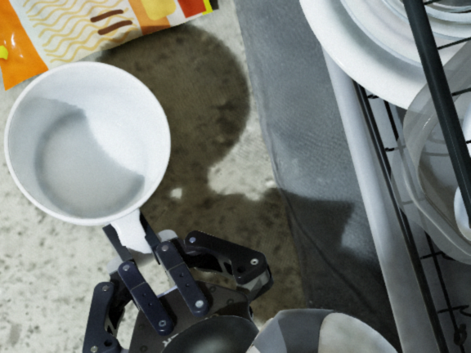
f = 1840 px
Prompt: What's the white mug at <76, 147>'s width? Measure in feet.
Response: 0.4 feet

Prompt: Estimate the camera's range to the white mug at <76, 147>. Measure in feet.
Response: 4.2 feet

